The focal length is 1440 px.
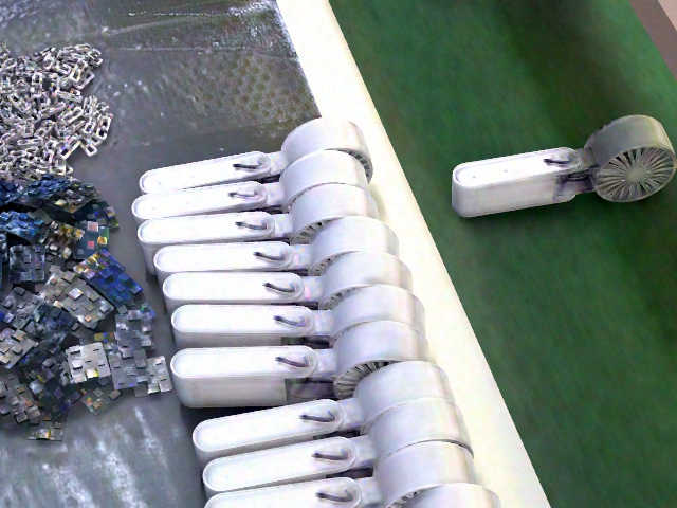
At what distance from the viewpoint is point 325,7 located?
4.151 ft

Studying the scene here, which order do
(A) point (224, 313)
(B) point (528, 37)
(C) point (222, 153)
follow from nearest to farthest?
(A) point (224, 313)
(C) point (222, 153)
(B) point (528, 37)

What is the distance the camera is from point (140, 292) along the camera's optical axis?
1.047 metres

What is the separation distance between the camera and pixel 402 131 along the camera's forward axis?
3.874 feet

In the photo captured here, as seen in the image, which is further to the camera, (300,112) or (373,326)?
(300,112)

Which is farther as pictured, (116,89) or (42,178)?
(116,89)

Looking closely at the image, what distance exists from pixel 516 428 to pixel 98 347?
29.8 centimetres

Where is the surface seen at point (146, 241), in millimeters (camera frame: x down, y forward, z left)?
(-9, 1041, 139)

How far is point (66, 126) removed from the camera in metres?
1.159

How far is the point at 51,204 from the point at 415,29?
1.228 feet

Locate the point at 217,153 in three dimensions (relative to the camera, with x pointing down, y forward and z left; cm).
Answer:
(-8.0, 114.9, 9.7)

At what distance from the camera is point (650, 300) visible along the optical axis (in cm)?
108.5

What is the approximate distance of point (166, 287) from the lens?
3.334 feet

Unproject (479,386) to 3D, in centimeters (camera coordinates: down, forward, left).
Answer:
(9.4, 102.3, -10.0)

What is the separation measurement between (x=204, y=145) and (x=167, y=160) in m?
0.033

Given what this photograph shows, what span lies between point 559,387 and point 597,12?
41.0 centimetres

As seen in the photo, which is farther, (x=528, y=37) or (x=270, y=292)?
(x=528, y=37)

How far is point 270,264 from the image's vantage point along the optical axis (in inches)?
40.31

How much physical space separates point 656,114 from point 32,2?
54.3 cm

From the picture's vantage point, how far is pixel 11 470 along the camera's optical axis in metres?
0.960

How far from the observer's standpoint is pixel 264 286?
1.012 m

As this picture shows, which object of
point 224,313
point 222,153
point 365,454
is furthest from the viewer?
point 222,153

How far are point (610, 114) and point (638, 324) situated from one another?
21.7cm
